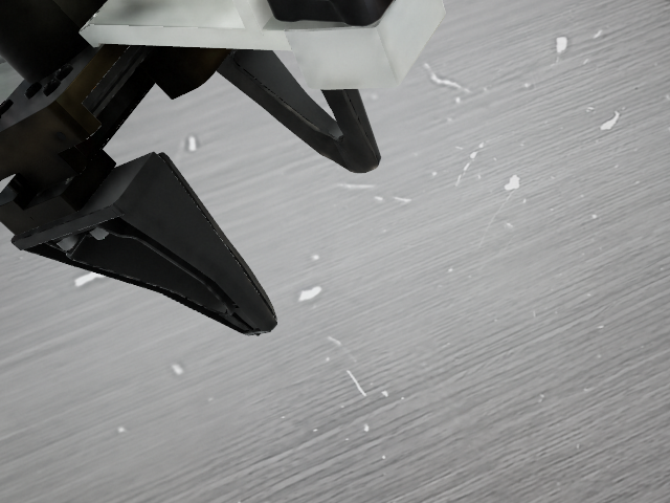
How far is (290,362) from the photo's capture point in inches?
25.23

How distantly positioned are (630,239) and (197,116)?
25.8 centimetres

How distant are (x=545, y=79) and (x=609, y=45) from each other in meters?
0.050

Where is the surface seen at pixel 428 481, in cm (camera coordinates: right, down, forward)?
(4.8, 11.7, 61.6)

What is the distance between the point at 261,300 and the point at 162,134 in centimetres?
35.1

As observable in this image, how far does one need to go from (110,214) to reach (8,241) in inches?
14.24

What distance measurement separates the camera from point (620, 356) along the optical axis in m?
0.653

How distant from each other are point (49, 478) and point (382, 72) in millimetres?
382

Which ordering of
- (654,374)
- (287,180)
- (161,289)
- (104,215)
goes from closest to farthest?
1. (104,215)
2. (161,289)
3. (654,374)
4. (287,180)

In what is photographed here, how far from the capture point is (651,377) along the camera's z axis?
648 mm

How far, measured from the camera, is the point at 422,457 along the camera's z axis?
621 millimetres

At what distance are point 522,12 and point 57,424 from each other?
0.376m

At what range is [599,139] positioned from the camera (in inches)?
28.15

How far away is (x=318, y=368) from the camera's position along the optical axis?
2.100 ft

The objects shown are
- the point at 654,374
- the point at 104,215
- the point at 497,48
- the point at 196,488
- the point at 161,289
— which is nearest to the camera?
the point at 104,215

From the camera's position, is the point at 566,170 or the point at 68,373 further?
the point at 566,170

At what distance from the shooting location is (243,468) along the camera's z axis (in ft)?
2.013

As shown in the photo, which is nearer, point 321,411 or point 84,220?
point 84,220

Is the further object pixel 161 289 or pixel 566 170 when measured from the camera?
pixel 566 170

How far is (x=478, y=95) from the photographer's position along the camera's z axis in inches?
28.51

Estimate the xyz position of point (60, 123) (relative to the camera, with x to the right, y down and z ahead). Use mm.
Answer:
(-71, -33, 315)

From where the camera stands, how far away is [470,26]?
2.449 feet

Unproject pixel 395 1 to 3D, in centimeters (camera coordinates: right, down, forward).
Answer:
(1.4, -5.9, 28.8)
